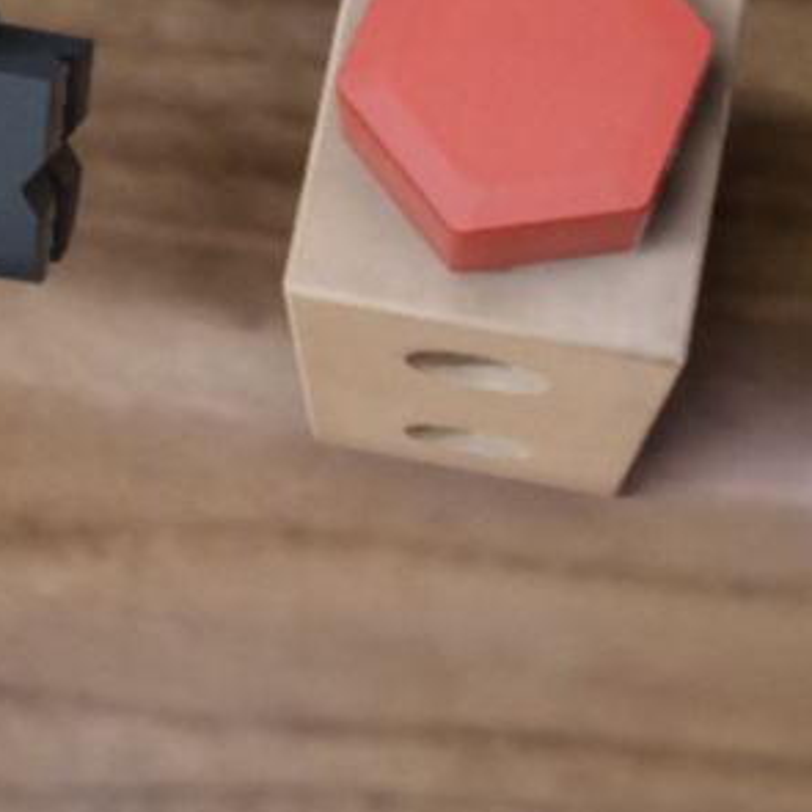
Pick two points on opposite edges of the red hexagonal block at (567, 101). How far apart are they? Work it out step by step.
Real size ≈ 2.3 cm
Opposite edges: (363, 17), (677, 147)
Apparent size = √((677 - 363)² + (147 - 17)²) = 340 px
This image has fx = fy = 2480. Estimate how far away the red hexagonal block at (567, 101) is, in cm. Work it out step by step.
Distance = focal length · real size / apparent size = 2480 · 2.3 / 340 = 16.8 cm
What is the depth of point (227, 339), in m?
0.238
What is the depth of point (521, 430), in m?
0.212
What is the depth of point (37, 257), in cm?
19.5
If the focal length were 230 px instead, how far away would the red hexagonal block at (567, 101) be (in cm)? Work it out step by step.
Distance = focal length · real size / apparent size = 230 · 2.3 / 340 = 1.6 cm
